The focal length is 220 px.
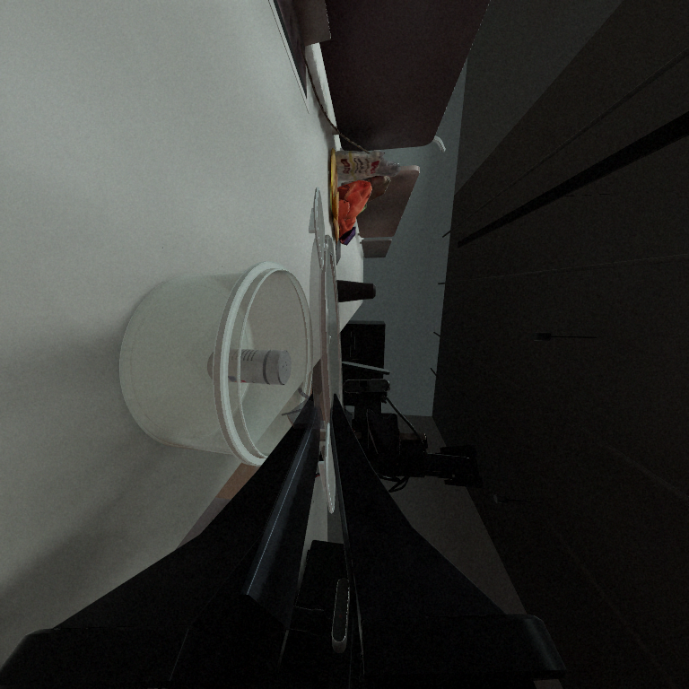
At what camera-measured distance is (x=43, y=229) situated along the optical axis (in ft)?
0.32

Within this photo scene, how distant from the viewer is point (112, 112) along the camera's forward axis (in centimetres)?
12.1

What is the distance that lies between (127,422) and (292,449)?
0.13 meters

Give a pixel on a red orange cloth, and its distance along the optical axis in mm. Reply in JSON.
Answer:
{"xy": [350, 199], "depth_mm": 800}

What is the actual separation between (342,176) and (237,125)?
0.75m

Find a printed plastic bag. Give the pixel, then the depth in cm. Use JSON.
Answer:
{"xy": [349, 169], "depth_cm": 78.6}

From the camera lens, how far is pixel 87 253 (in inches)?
4.39

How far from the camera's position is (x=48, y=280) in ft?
0.32

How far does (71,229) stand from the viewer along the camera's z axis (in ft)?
0.34

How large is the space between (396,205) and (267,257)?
54.16 inches

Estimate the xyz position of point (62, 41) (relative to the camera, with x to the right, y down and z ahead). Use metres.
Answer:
(-0.130, -0.140, 0.101)

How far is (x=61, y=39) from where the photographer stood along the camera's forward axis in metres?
0.10

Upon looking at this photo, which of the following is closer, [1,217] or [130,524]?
[1,217]

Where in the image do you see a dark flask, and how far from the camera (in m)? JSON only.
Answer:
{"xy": [349, 289], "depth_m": 0.842}

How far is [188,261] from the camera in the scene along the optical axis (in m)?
0.17

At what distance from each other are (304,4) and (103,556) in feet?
2.46

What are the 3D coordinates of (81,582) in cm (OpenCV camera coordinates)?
(-13.5, 12.2, 11.2)

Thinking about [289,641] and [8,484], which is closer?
[8,484]

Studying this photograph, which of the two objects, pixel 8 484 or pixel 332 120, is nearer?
pixel 8 484

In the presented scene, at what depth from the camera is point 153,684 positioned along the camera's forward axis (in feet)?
0.09
